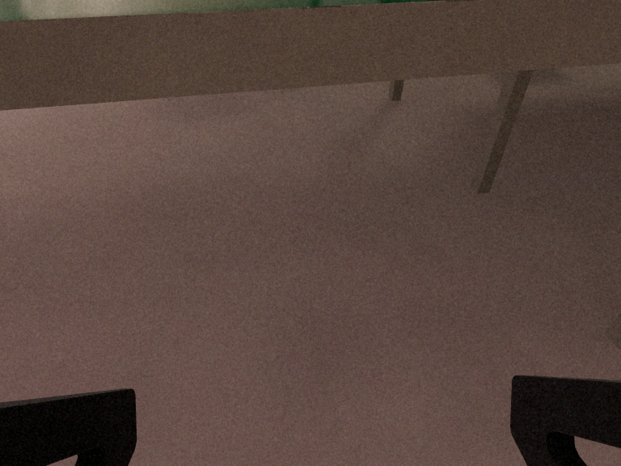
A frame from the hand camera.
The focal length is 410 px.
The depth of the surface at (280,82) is 6.1 inches.
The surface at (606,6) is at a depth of 6.4 inches.
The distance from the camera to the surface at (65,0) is 5.7 inches.
